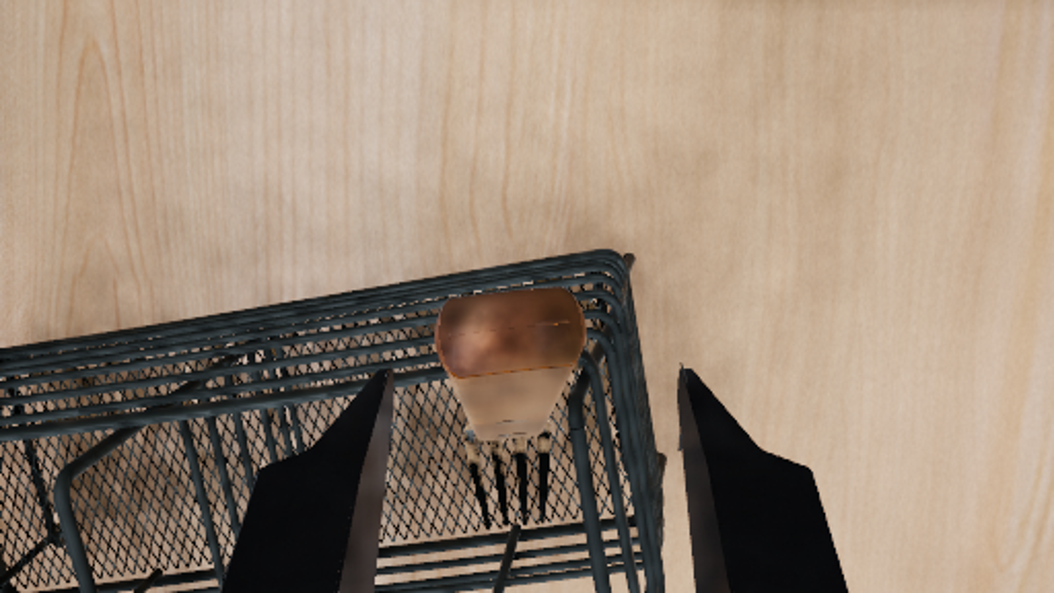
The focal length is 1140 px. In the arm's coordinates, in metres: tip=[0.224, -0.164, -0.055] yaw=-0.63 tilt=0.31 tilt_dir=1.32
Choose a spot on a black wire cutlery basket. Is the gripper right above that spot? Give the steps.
Black wire cutlery basket: pixel (377, 301)
Going straight down, the gripper lands at: (541, 354)
Gap right in the image ≈ -0.054 m
Gap up in the image ≈ -0.016 m (as if seen from straight overhead; perspective puts the point's pixel above the landing spot)
Image right, in the arm's axes = (cos(yaw), sin(yaw)) = (cos(-0.63), sin(-0.63)) = (0.808, -0.589)
Image up, in the arm's axes = (-sin(yaw), cos(yaw)) = (0.589, 0.808)
Move = gap right * image right + gap up * image up = -0.054 * (0.808, -0.589) + (-0.016) * (0.589, 0.808) = (-0.053, 0.019) m
Goal = tip + move = (0.224, -0.164) + (-0.053, 0.019) = (0.171, -0.145) m
Distance to move = sqrt((-0.053)^2 + 0.019^2) = 0.056 m
Lined up (within 0.02 m)? 0.056 >= 0.02, so no
